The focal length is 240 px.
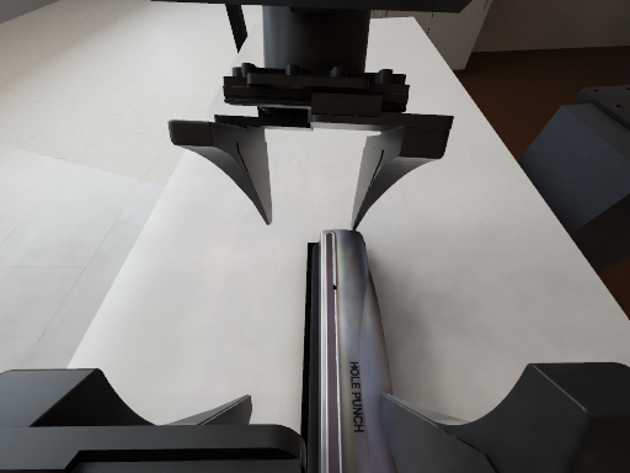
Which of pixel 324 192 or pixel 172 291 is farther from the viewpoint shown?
pixel 324 192

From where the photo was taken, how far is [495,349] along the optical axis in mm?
187

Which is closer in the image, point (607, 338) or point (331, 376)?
point (331, 376)

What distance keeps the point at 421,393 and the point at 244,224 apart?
22.6cm

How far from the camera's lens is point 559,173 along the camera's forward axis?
1.027 ft

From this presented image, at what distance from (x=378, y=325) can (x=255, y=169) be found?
14.0 cm

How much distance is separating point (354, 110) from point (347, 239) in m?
0.122

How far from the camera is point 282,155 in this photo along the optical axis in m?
0.339

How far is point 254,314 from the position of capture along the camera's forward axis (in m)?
0.211

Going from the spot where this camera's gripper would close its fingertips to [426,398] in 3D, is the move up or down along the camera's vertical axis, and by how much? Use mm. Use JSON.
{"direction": "down", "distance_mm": 22}

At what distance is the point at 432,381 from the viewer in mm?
177

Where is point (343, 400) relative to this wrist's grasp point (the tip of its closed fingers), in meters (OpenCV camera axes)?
(0.017, 0.003, 0.004)

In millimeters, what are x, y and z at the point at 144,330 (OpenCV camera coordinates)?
(-150, 83, 208)

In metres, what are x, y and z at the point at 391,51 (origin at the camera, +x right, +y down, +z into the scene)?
(0.174, -0.420, 0.537)

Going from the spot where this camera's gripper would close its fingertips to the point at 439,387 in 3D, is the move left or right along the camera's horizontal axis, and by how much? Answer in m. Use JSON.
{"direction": "right", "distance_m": 0.091}

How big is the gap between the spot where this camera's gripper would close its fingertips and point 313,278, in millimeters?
91

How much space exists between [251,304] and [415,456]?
6.28 inches

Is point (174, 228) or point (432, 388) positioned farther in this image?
point (174, 228)

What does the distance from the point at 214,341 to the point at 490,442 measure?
19.6 centimetres

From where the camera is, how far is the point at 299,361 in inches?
7.42

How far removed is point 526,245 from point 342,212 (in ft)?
0.613

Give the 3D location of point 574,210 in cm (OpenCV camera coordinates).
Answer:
(32.4, -3.3, 29.6)

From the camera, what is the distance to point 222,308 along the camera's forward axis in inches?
8.51

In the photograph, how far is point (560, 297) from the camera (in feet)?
0.679

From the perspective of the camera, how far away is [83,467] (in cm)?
3.1

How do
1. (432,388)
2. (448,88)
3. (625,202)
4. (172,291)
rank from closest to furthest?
1. (432,388)
2. (172,291)
3. (625,202)
4. (448,88)

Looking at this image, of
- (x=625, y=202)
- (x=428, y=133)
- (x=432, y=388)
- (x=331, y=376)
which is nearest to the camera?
(x=428, y=133)
